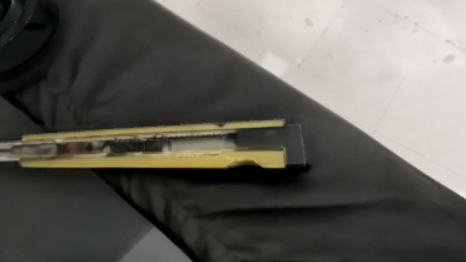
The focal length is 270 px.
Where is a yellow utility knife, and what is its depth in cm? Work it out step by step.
Pixel: (191, 141)
Opposite edges: (124, 128), (125, 167)
Size in the image = √((125 − 124)² + (167 − 128)²) = 39 px
Real size ≈ 1.7 cm
Distance = focal length × real size ÷ size in the image = 270 × 1.7 ÷ 39 = 11.8 cm
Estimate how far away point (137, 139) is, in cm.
11.1
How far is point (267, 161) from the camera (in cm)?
10.2
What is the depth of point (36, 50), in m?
0.130
